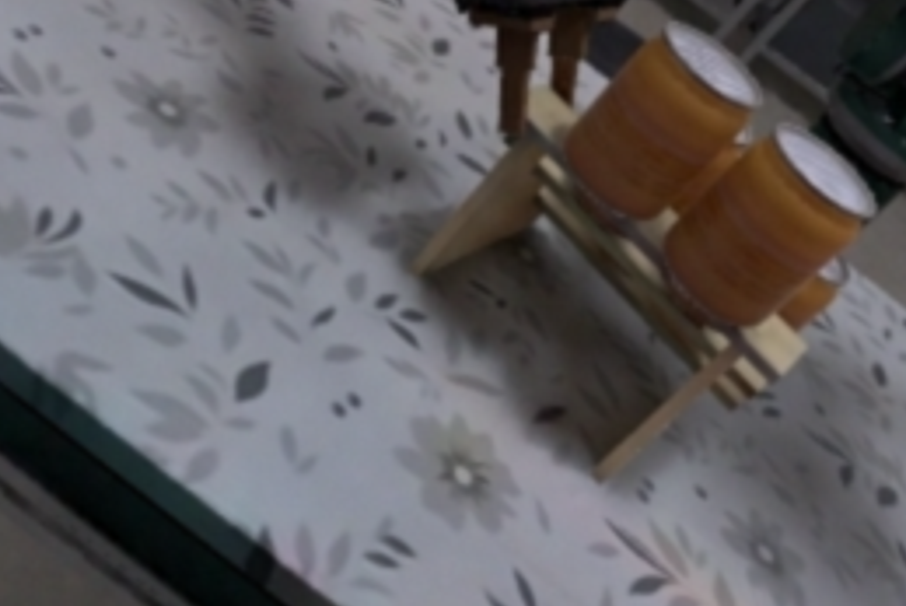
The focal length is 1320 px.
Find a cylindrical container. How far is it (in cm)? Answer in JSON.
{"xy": [750, 260], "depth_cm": 63.5}
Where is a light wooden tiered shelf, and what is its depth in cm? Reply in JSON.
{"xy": [526, 190], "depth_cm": 80.0}
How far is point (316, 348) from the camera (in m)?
0.67
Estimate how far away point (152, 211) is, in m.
0.68
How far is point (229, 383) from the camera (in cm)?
61.9
